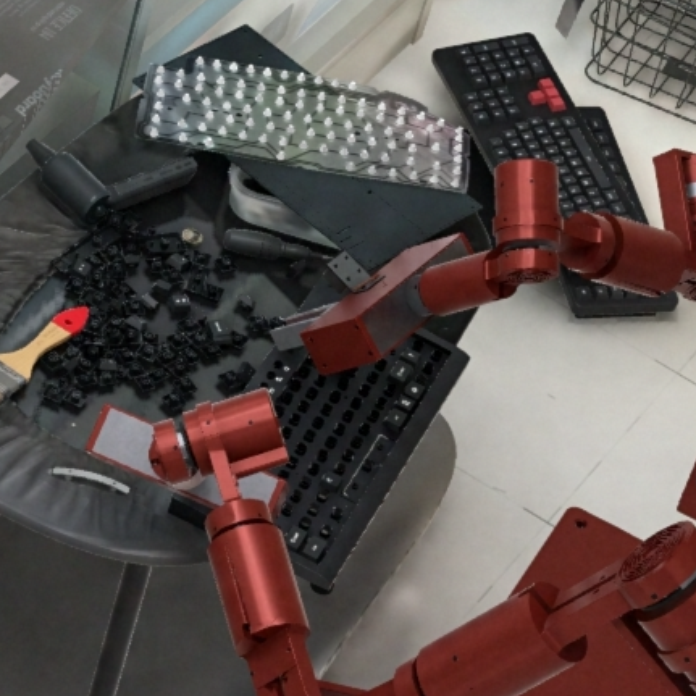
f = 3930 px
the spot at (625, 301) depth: 4.35 m
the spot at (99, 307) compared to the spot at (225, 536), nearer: The spot at (225, 536)
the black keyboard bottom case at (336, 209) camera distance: 3.66 m
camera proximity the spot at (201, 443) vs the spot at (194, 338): The spot at (201, 443)
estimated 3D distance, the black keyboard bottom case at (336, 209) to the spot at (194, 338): 0.20 m
